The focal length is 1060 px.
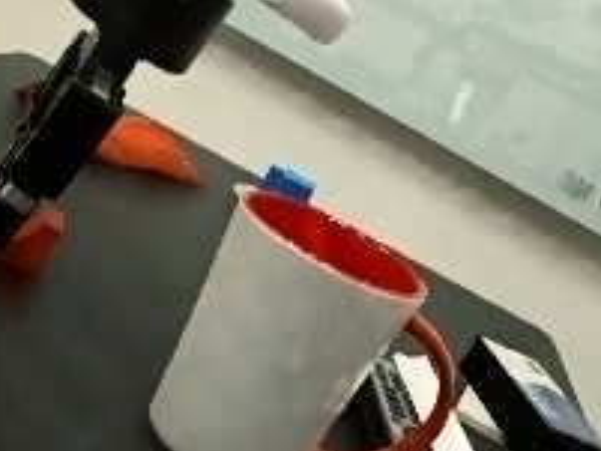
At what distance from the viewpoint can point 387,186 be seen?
5.006 feet

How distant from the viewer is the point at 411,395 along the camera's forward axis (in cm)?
61.7

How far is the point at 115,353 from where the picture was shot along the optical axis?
0.521 m

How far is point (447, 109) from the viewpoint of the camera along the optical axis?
1.453m

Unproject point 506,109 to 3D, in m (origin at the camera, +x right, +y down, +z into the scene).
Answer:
(0.265, -0.152, 1.421)

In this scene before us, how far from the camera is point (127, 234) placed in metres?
0.698

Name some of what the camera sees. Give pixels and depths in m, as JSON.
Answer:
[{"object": "whiteboard eraser box", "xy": [545, 443], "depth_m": 0.647}, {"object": "orange cloth", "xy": [127, 138], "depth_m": 0.861}]

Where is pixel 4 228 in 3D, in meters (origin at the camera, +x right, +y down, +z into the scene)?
(-0.149, 0.002, 0.520)

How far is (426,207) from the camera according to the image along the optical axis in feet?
4.933

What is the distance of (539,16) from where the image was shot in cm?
140.1

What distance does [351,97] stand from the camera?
60.79 inches
